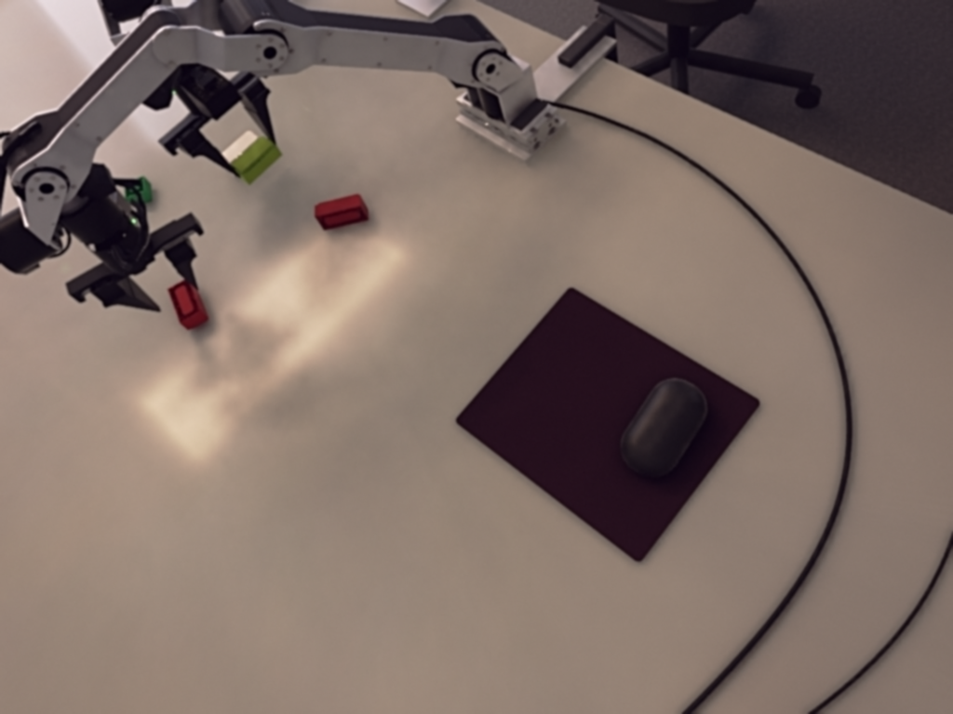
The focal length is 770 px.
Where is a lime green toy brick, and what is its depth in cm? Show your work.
Pixel: (253, 167)
Endpoints: (239, 175), (274, 143)
Apparent size = √((274 − 239)² + (175 − 143)²) = 47 px
Physical size ≈ 6.5 cm
Depth = focal length × physical size / apparent size = 770 × 6.5 / 47 = 106.5 cm
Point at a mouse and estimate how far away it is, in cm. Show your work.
Pixel: (665, 438)
Endpoints: (635, 470), (692, 385)
Apparent size = √((692 − 635)² + (470 − 385)²) = 102 px
Physical size ≈ 10.4 cm
Depth = focal length × physical size / apparent size = 770 × 10.4 / 102 = 78.5 cm
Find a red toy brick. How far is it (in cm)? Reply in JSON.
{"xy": [187, 298], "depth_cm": 98.8}
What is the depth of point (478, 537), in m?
0.79
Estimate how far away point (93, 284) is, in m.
0.88
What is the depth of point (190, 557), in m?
0.85
